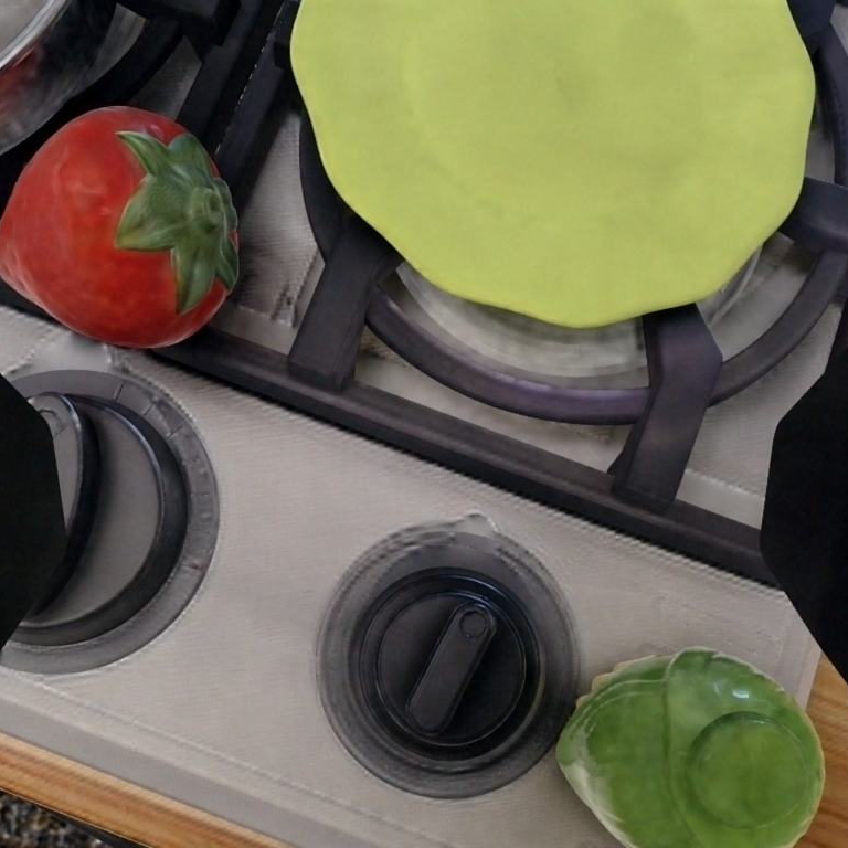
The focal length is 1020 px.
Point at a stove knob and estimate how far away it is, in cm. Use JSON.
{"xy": [441, 689], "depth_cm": 17.1}
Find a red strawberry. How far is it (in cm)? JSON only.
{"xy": [144, 246], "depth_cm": 16.3}
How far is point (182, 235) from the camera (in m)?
0.17
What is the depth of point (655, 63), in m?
0.20
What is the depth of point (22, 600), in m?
0.08
